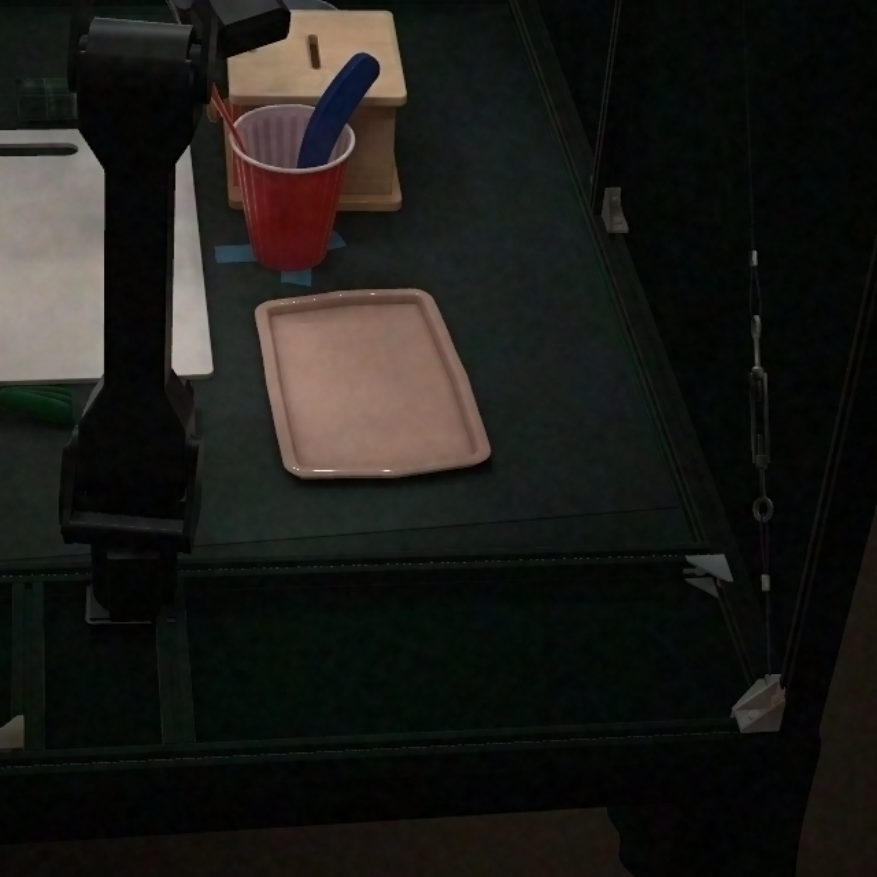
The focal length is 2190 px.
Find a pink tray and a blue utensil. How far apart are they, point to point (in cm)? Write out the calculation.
Pink tray: at (354, 365), depth ≈ 170.3 cm
Blue utensil: at (346, 85), depth ≈ 175.7 cm
Difference in the image plane ≈ 22.7 cm
Depth difference = 175.7 - 170.3 = 5.4 cm
Straight-line distance = √(difference in the image plane² + depth difference²) = √(22.7² + 5.4²) = 23.3 cm
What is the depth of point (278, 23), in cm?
152.3
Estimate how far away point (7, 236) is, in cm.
180.6
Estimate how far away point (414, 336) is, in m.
1.74
